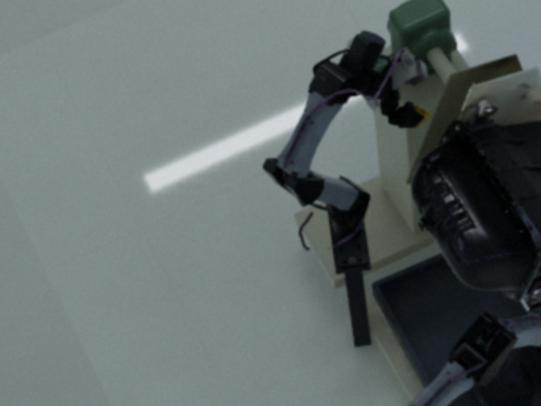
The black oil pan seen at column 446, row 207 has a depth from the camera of 3.99 m.
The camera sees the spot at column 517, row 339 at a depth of 4.13 m.
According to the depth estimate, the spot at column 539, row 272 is 4.09 m from the camera.
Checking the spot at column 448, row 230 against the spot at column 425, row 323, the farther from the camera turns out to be the spot at column 425, row 323.
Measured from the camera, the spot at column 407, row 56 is 4.05 m away.
